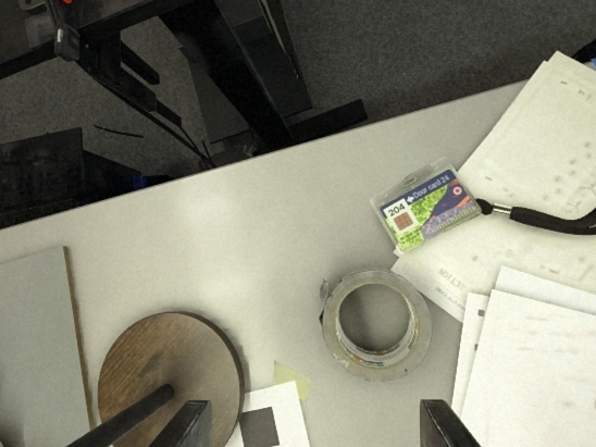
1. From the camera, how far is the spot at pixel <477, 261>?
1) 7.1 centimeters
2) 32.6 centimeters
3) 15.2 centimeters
2)
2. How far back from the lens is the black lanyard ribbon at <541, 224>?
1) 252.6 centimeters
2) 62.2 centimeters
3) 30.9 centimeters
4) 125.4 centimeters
3)
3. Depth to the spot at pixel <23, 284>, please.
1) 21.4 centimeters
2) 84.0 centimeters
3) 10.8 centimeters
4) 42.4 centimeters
4)
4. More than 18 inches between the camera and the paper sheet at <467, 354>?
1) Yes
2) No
2)
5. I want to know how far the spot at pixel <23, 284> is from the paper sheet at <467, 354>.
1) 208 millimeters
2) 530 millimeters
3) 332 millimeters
2)
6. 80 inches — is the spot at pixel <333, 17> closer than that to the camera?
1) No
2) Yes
2)
